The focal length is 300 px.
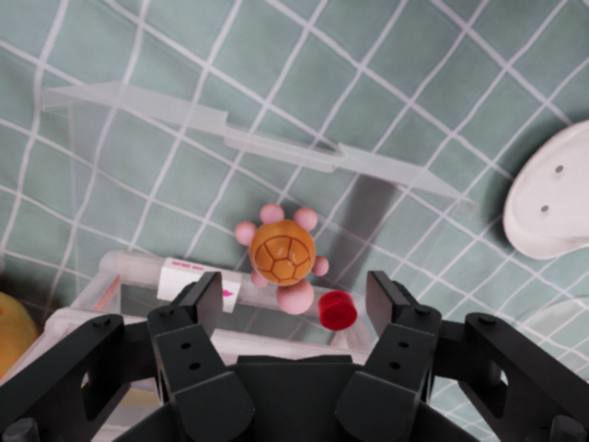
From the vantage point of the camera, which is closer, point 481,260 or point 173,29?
point 173,29

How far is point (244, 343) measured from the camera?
188 mm

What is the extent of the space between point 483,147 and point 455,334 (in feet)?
0.532

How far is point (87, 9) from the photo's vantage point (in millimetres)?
163

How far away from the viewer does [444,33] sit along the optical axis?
0.177 m

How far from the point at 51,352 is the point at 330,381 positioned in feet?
0.246

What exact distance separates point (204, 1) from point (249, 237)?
137mm

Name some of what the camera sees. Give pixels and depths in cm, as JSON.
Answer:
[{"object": "red cap", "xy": [342, 310], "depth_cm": 25.8}, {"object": "turtle toy", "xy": [269, 244], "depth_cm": 19.6}]

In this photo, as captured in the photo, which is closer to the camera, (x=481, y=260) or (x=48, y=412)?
(x=48, y=412)

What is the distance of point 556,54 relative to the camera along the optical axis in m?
0.186

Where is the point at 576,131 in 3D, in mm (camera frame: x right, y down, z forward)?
(183, -58, 197)

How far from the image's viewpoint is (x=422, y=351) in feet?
0.243

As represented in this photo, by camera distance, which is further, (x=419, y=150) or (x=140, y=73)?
(x=419, y=150)

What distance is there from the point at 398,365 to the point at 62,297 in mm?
278

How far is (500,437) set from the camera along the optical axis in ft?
0.271

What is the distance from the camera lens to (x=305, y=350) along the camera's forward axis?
194 millimetres

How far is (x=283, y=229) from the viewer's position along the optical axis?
20.0cm

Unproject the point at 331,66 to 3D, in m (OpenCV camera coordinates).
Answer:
(0.022, -0.092, 0.182)
